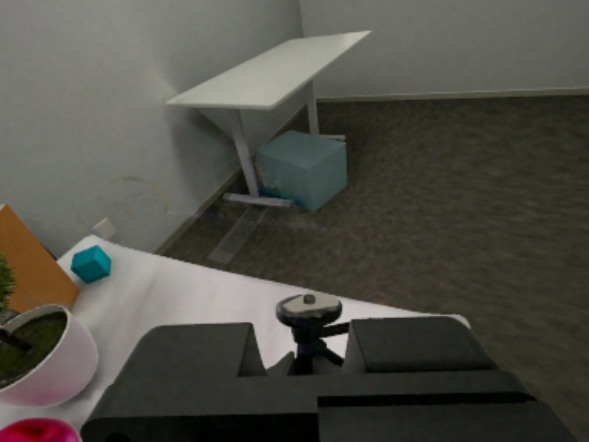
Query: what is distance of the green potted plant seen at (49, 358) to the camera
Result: about 272 mm
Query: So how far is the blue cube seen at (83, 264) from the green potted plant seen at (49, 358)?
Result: about 207 mm
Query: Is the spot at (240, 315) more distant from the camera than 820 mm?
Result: no
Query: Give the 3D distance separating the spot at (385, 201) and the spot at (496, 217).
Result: about 527 mm
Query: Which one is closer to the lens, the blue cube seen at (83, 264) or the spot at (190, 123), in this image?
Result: the blue cube seen at (83, 264)
